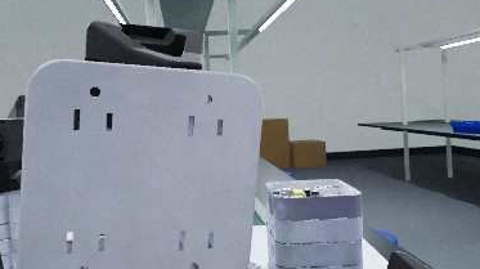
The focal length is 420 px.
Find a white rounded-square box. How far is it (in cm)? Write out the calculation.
Position in the image: (162, 151)
Opposite edges: (22, 176), (256, 196)
Size in the image = sqrt((256 - 22)^2 + (196 - 176)^2) = 235 px
Real size: about 9.3 cm
Distance = focal length * real size / size in the image = 420 * 9.3 / 235 = 16.6 cm
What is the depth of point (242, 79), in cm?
17.2
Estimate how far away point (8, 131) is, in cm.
24.0
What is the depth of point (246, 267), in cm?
18.0
